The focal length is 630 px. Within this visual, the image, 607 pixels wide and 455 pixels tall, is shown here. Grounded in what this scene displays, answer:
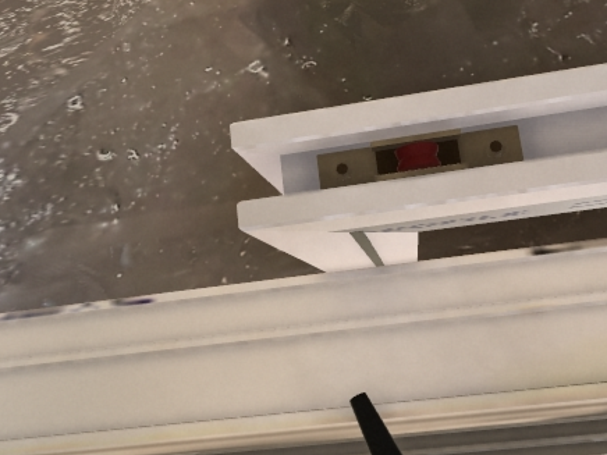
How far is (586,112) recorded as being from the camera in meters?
0.20

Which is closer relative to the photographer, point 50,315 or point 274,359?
point 274,359

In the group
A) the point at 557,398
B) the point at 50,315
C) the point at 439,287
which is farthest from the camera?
the point at 50,315

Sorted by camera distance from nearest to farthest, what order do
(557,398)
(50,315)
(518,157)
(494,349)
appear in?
(518,157), (557,398), (494,349), (50,315)

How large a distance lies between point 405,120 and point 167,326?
0.25m

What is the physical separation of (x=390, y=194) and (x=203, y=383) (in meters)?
0.22

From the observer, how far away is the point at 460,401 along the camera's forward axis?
0.33 m

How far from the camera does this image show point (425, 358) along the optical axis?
1.141 ft

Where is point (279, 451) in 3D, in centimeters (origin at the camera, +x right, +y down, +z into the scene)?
(-3.4, 31.6, 90.3)

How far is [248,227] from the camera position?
19.6cm

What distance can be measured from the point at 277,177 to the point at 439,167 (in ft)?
0.24

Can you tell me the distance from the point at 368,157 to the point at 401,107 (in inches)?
0.75

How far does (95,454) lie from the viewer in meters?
0.39

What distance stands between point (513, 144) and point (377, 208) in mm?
47

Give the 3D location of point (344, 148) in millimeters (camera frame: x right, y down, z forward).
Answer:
(14, -27, 208)

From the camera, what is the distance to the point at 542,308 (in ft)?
1.13

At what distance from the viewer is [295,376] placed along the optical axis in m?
0.36

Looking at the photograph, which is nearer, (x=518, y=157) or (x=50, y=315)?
(x=518, y=157)

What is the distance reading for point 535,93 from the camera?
0.19 metres

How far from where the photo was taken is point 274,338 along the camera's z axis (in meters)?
0.37

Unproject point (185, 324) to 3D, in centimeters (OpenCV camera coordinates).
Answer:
(-7.1, 5.9, 38.6)

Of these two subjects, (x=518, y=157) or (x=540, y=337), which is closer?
(x=518, y=157)

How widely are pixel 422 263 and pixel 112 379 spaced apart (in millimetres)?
197
